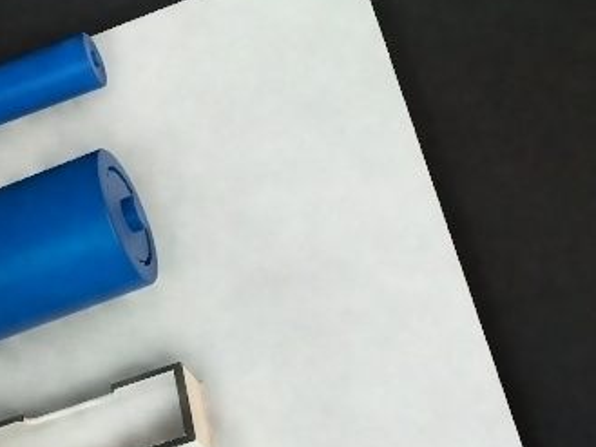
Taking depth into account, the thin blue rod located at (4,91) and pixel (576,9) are 144 millimeters apart.
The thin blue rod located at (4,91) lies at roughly 314 millimeters from the camera.
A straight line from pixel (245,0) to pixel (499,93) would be 73 millimeters long.
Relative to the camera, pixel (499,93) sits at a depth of 296 millimeters.
